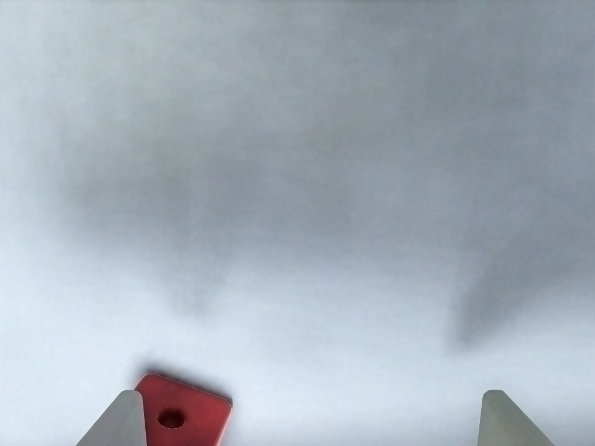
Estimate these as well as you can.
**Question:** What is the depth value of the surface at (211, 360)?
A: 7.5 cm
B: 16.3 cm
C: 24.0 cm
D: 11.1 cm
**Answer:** B

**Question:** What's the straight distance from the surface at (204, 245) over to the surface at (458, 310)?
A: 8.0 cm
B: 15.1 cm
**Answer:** A

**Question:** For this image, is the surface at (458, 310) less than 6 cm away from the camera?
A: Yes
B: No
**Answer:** B

